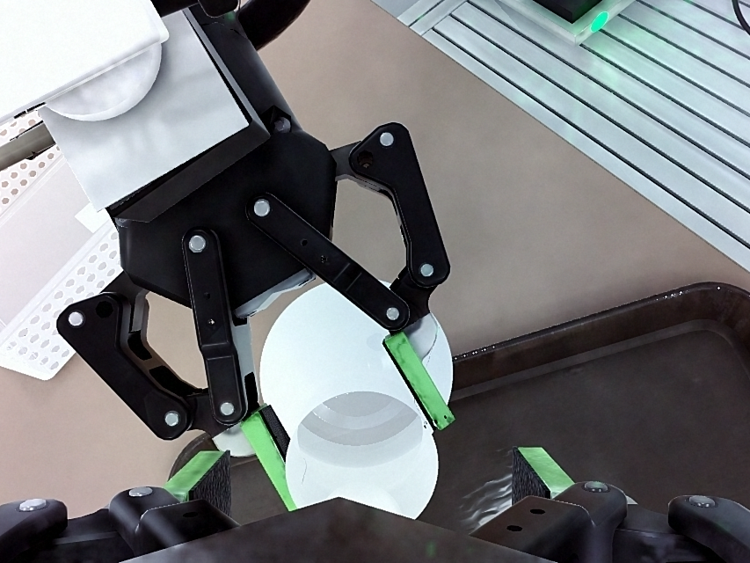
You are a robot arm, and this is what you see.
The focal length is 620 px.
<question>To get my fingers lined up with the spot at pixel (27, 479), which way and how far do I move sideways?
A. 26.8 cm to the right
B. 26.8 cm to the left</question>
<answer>B</answer>
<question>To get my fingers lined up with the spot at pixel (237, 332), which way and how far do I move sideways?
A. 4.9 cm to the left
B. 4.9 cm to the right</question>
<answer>A</answer>
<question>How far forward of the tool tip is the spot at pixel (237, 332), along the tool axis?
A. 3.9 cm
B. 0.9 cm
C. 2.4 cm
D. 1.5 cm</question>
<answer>A</answer>
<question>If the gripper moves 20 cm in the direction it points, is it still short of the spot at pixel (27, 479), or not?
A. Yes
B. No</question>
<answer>A</answer>
